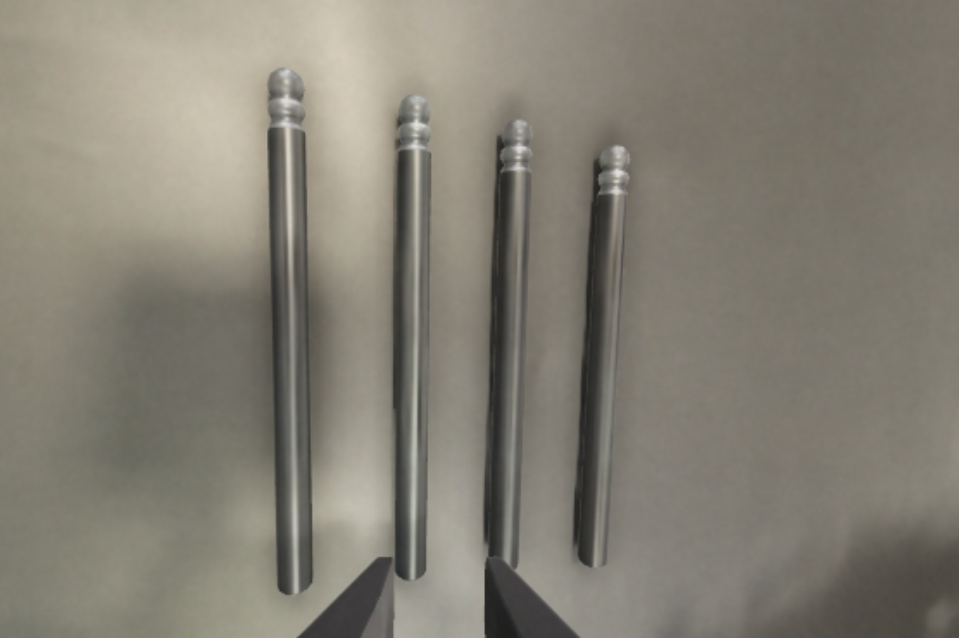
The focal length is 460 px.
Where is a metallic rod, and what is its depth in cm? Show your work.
Location: (295, 299)
Opposite edges: (285, 67), (294, 594)
Apparent span = √((294 - 285)² + (594 - 67)²) = 527 px
Physical span ≈ 14.1 cm
Depth = focal length · physical span / apparent span = 460 · 14.1 / 527 = 12.3 cm
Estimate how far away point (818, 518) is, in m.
0.196
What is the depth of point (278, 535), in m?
0.128
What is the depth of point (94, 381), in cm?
11.8
